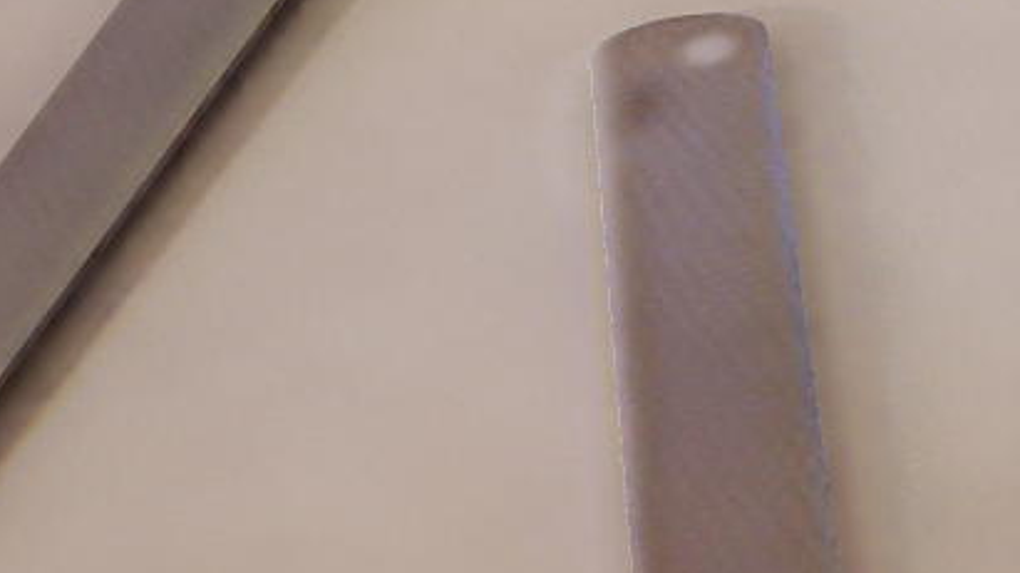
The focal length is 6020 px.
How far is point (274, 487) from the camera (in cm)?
68.7
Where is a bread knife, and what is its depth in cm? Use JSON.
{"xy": [115, 105], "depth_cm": 75.5}
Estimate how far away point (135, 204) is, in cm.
73.7
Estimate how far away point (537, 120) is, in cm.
74.3
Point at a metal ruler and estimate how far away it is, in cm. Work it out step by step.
Position in the image: (723, 417)
Edges: (615, 382), (810, 365)
Size in the image = √((810 − 615)² + (382 − 365)²) = 196 px
Real size ≈ 2.2 cm
Depth = focal length × real size / size in the image = 6020 × 2.2 / 196 = 67.6 cm
